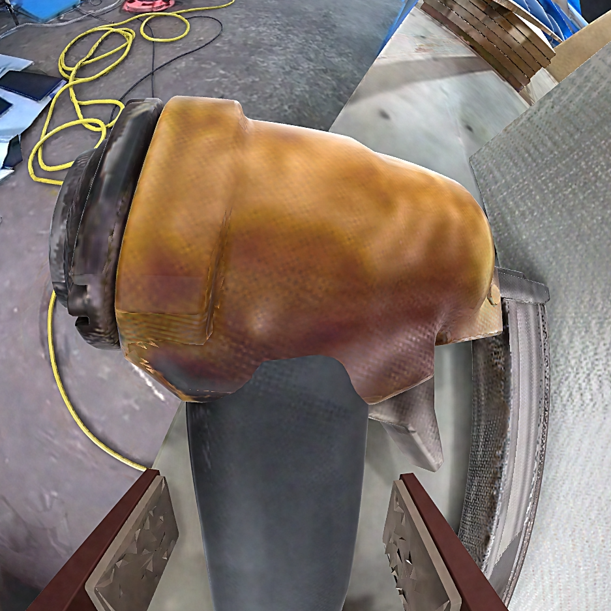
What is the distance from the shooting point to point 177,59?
0.747m

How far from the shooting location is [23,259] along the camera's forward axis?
49.6 cm

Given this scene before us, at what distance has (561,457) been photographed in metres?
0.103

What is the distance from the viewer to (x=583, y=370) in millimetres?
100

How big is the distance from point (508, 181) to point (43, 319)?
736 mm

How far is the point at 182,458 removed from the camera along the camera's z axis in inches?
3.41

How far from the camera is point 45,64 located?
59.7 cm

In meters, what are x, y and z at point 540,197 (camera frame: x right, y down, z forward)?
(0.119, -0.055, 0.124)

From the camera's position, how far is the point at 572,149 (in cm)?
10.1

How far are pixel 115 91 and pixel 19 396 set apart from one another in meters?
0.830

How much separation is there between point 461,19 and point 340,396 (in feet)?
1.444

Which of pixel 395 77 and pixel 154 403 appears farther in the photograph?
pixel 154 403

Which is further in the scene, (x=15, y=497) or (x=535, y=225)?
(x=15, y=497)

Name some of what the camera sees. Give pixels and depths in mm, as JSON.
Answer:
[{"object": "stacked panels", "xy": [518, 36], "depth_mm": 210}, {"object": "yellow hose", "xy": [92, 437], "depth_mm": 464}]

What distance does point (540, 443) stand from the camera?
0.100m

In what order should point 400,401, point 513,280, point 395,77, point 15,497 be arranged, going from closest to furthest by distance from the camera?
1. point 400,401
2. point 513,280
3. point 395,77
4. point 15,497

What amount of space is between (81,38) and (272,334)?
1413mm

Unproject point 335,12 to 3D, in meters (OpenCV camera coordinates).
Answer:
(0.166, -1.480, 1.121)
